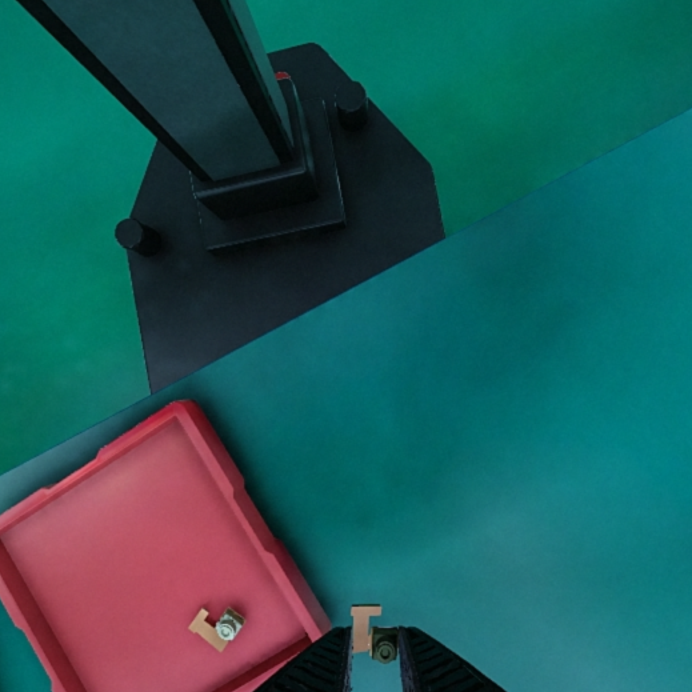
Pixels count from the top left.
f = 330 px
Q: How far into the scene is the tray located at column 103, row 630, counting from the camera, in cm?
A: About 12.3 cm.
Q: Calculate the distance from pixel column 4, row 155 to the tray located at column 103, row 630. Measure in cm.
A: About 142.6 cm.
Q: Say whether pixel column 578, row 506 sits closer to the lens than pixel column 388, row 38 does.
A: Yep.
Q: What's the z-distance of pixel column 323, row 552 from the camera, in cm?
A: About 12.0 cm.
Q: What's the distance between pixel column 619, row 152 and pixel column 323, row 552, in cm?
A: About 18.1 cm.
